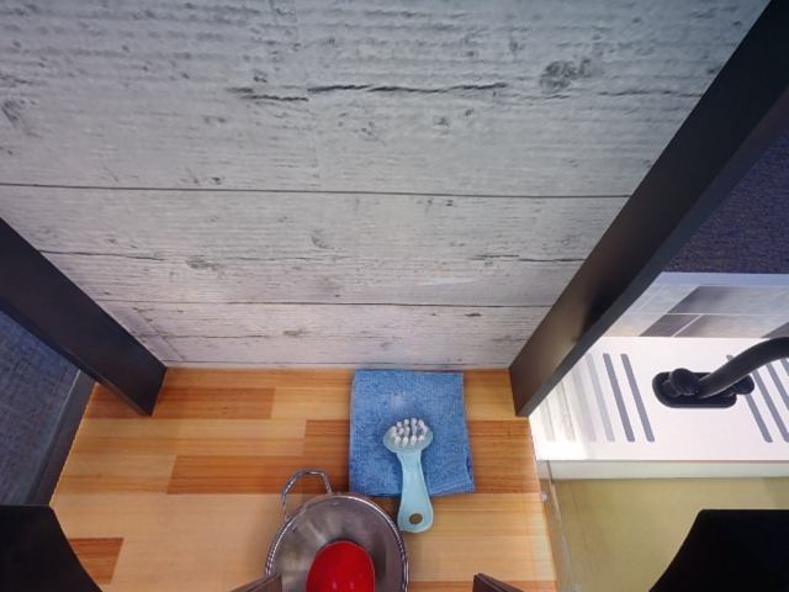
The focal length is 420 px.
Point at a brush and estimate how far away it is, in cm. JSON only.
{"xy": [408, 454], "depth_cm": 33.2}
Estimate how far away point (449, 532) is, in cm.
32.3
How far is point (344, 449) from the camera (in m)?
0.352
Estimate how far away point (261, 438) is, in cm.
35.4
